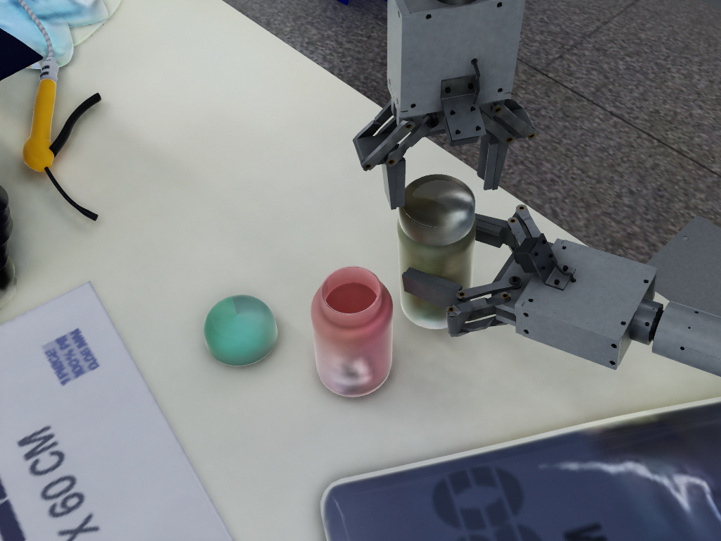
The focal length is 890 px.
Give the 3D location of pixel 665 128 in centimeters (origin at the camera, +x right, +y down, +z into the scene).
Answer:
(76.8, -35.7, 224.4)

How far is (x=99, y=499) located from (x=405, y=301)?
34.1cm

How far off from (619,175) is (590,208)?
5.41 inches

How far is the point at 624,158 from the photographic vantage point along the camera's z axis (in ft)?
7.153

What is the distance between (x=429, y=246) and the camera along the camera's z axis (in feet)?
2.618

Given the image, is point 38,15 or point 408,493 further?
point 38,15

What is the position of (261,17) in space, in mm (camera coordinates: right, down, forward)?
(-284, -727, 2561)

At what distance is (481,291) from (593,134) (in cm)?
156.7

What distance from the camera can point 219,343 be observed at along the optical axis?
88.1 centimetres

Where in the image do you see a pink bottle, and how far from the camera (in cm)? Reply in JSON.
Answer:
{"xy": [343, 301], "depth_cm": 86.8}

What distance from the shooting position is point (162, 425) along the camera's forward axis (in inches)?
33.78

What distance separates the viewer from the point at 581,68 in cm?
239.3

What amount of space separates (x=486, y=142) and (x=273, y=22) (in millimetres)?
1916

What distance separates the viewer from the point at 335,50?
2.461 metres

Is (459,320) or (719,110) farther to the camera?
(719,110)

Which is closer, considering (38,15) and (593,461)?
(593,461)

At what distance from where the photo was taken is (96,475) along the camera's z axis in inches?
32.56

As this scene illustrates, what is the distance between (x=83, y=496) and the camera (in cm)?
81.4
